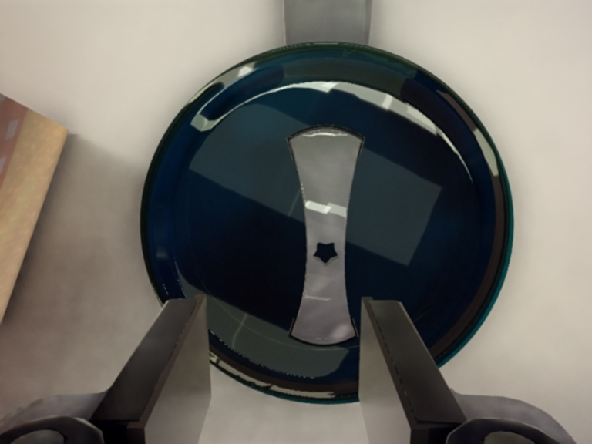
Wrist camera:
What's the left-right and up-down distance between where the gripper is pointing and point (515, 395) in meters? 0.090 meters right, 0.065 meters down
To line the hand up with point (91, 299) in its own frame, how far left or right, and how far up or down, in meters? 0.077 meters left, 0.025 meters down
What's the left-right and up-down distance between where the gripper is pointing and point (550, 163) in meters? 0.092 meters right, 0.028 meters up
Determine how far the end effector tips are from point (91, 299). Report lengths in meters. Around 0.119 meters
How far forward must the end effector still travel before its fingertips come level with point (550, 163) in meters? Around 0.083 meters
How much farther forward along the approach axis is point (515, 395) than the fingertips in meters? Around 0.085 meters
